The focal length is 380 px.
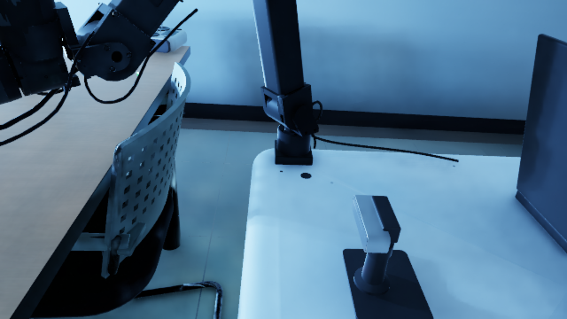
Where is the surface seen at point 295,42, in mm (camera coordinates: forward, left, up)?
(567, -18, 173)

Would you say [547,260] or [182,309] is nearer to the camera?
[547,260]

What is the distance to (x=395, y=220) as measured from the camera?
38.6cm

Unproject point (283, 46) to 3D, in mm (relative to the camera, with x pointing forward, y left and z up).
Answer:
(557, 1, 165)

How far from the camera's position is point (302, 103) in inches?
24.51

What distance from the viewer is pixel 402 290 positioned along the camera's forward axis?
17.47 inches

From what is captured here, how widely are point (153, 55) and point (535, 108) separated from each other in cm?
104.4

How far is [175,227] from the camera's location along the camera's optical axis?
146.1cm

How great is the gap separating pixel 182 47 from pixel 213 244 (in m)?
0.772

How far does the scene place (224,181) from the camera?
1.959m

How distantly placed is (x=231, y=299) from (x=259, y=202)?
0.862 m

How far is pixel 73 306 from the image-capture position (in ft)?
2.491

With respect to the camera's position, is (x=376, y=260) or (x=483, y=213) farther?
(x=483, y=213)

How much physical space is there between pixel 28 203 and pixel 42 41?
266 millimetres

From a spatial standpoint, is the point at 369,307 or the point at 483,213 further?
the point at 483,213

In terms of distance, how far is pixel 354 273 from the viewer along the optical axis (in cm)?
45.7

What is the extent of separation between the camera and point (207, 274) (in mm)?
1415
